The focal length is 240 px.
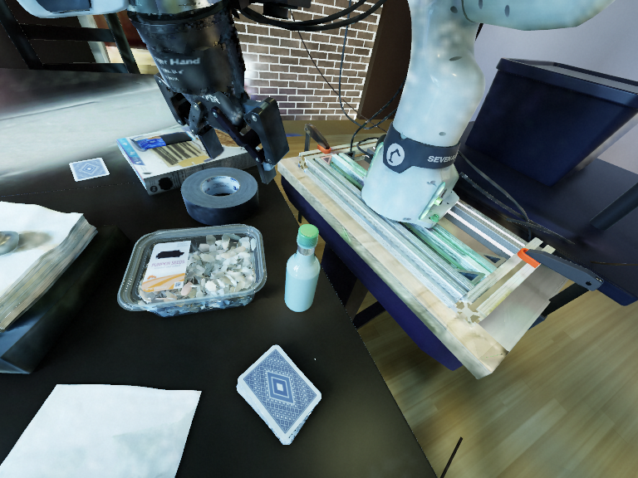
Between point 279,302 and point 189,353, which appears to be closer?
point 189,353

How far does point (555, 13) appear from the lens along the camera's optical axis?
232mm

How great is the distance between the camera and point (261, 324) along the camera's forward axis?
37.3 centimetres

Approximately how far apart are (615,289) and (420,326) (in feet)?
1.194

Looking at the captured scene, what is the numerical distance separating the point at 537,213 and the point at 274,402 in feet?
2.232

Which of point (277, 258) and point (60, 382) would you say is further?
point (277, 258)

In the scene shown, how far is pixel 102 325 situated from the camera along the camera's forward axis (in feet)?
1.120

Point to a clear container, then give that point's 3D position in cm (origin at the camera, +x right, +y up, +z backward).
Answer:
(148,281), at (-22.8, -5.7, -32.5)

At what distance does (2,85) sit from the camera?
83.1 cm

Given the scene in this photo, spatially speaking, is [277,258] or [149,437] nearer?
[149,437]

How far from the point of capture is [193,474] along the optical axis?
0.831 feet

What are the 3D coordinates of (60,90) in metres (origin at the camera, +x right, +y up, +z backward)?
(-0.918, 0.526, -0.861)

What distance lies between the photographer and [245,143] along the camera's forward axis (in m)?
0.253

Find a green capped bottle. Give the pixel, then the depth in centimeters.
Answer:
(300, 281), 32.8 centimeters

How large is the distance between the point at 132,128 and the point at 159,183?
14.50 inches

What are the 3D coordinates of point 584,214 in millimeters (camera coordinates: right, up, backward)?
(652, 60, -596)

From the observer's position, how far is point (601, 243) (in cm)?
51.7

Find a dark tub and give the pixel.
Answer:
(514,120)

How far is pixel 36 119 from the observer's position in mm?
706
